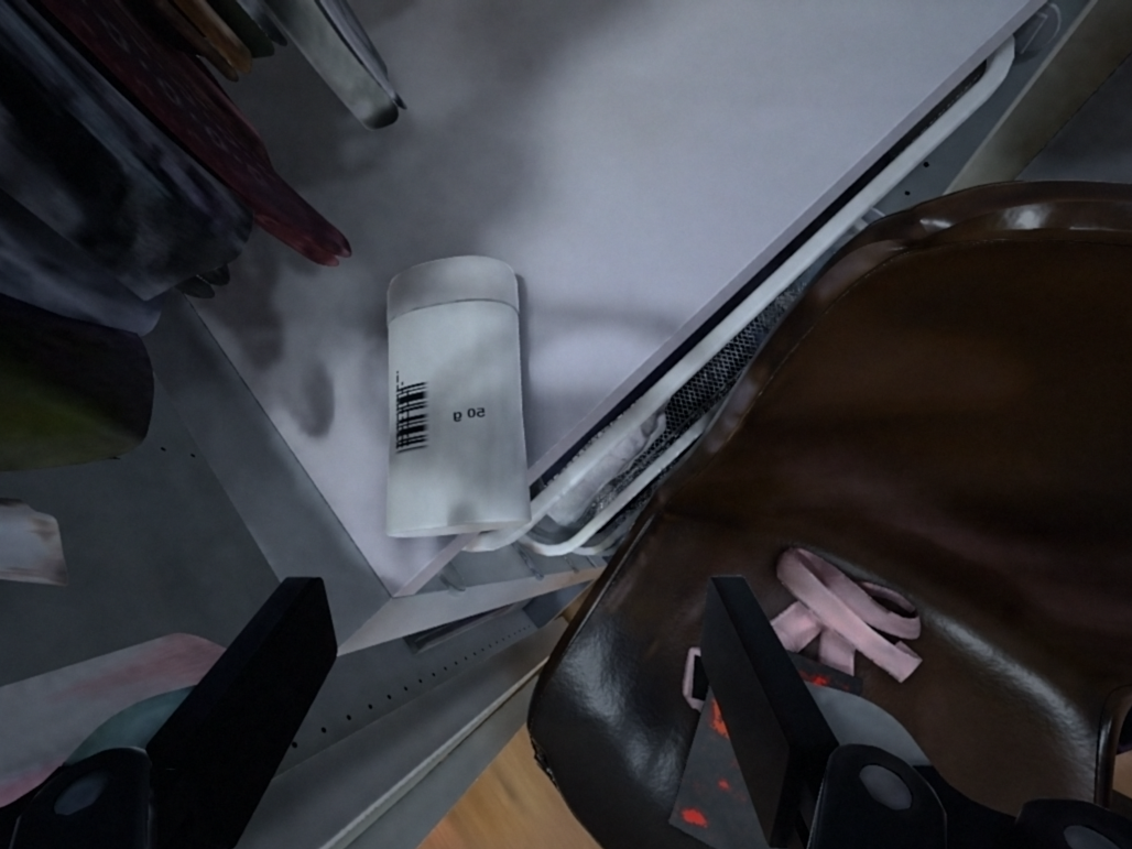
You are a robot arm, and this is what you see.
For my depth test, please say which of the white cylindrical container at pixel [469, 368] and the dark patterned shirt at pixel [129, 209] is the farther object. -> The white cylindrical container is the more distant one.
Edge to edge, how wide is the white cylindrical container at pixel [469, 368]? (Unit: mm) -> Probably around 53 mm.
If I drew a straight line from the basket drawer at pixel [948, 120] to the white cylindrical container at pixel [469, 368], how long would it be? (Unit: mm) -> My estimate is 304 mm.
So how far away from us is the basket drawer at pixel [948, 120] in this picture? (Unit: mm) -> I'd estimate 271 mm.
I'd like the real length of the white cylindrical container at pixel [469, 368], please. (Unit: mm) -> It's about 113 mm long.
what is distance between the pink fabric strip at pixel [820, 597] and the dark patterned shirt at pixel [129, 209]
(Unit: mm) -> Just about 616 mm.
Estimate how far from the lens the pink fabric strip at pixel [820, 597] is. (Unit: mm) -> I'd estimate 535 mm.
